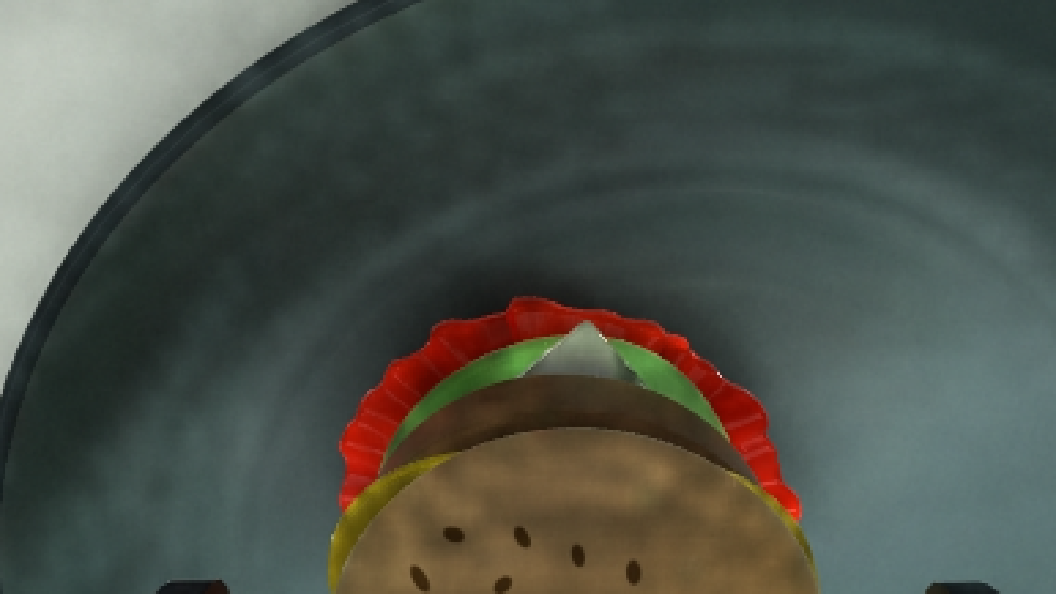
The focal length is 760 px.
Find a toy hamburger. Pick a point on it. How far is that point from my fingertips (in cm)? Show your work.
Where the fingertips would meet: pixel (568, 571), depth ≈ 10.8 cm
Toy hamburger: pixel (526, 513), depth ≈ 8.7 cm
Ahead = object depth - fingertip depth = 8.7 - 10.8 = -2.1 cm
Right of the fingertips ≈ -0.6 cm
Down from the fingertips ≈ -1.1 cm
Total distance = √(ahead² + right² + down²) = √((-2.1)² + (-0.6)² + (-1.1)²) = 2.4 cm
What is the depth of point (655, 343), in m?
0.119
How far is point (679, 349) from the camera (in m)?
0.120
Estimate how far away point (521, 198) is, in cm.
13.0
